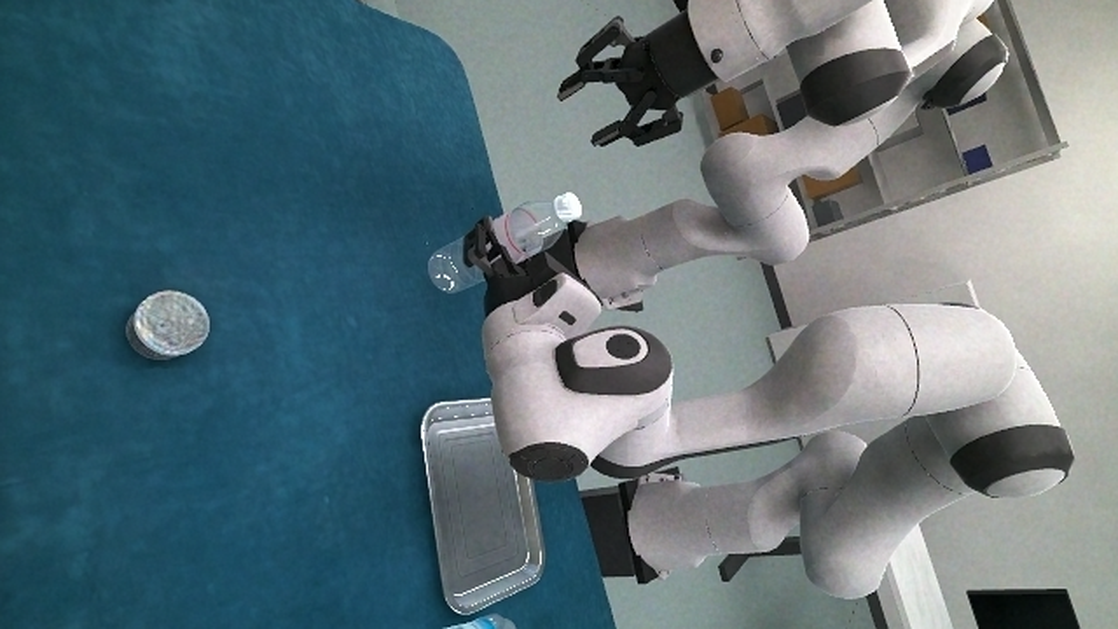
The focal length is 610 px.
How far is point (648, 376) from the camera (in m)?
0.555
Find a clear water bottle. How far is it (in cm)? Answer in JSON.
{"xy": [540, 219], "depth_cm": 71.2}
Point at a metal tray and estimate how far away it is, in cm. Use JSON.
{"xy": [476, 490], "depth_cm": 82.1}
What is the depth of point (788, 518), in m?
0.966
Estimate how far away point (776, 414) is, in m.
0.619
